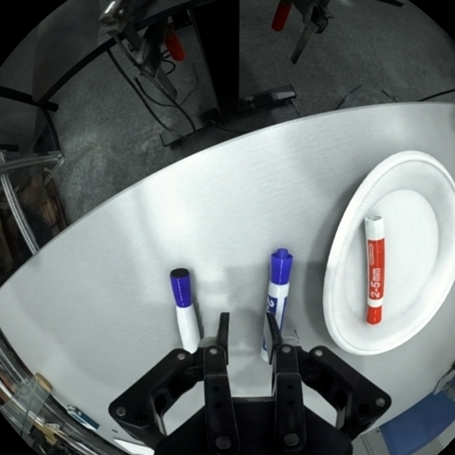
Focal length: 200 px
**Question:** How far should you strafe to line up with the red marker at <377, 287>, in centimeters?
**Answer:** Probably 12.7 centimeters right.

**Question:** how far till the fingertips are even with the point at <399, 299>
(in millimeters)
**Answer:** 30 millimeters in the pointing direction.

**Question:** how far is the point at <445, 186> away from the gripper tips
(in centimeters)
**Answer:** Around 24.8 centimeters to the point at <445, 186>.

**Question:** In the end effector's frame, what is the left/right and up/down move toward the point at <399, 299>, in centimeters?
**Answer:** To line the gripper up with the point at <399, 299> in its own frame, it should move 18.9 centimeters right and 1.7 centimeters down.

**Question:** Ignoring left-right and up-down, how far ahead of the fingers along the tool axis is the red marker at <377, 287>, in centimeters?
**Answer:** Still 1.4 centimeters.

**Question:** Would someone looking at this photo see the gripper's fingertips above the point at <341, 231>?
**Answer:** No.

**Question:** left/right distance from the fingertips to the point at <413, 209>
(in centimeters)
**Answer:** It's 18.0 centimeters right.

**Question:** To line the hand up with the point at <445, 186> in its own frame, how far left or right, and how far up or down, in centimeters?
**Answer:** Move the gripper 21.6 centimeters right and 12.2 centimeters up.

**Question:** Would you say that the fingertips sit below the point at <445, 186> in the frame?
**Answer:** Yes.

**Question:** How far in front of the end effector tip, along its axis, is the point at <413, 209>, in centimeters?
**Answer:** 3.3 centimeters from the fingertips.

